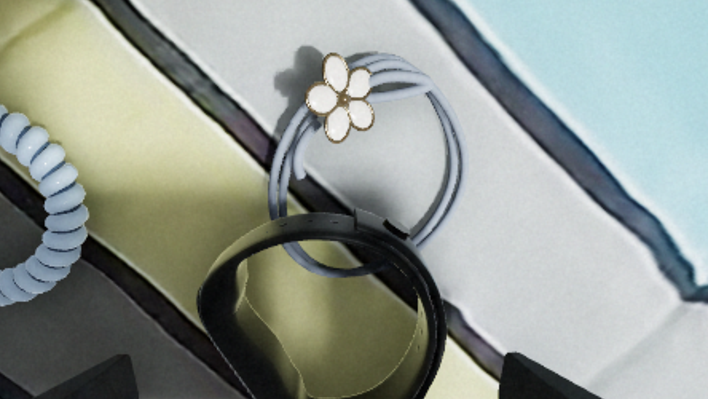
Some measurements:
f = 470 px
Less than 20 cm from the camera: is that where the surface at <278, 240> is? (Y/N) Y
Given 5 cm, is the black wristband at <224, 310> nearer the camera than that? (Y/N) N
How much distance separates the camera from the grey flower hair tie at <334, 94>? 10.5 cm
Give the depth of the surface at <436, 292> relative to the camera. 10.9 cm
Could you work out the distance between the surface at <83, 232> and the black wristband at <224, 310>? 4.4 cm
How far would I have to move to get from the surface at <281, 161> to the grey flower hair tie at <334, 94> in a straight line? 2.2 cm
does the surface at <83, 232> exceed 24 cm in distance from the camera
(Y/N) N
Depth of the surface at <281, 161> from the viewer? 11.5 cm
